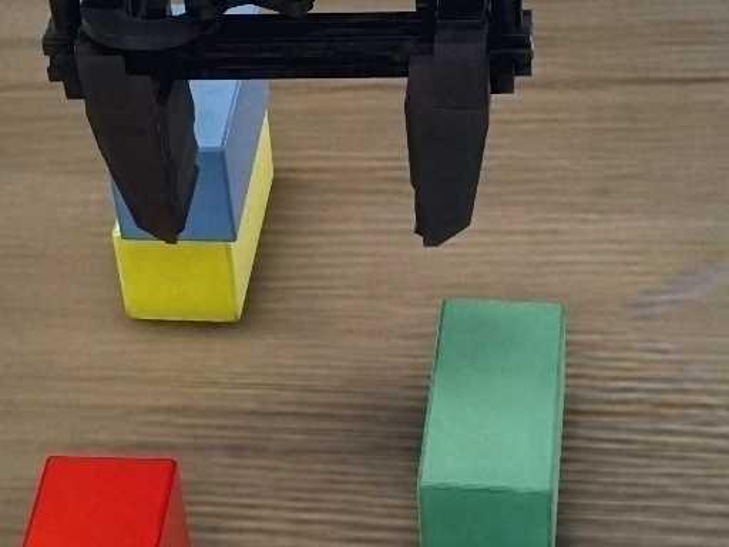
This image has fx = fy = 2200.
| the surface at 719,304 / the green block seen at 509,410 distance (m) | 0.09 |
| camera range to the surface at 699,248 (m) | 0.56 |
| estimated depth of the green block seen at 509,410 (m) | 0.48 |
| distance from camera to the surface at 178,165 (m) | 0.46 |
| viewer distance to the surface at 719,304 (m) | 0.54 |
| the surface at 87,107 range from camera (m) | 0.45 |
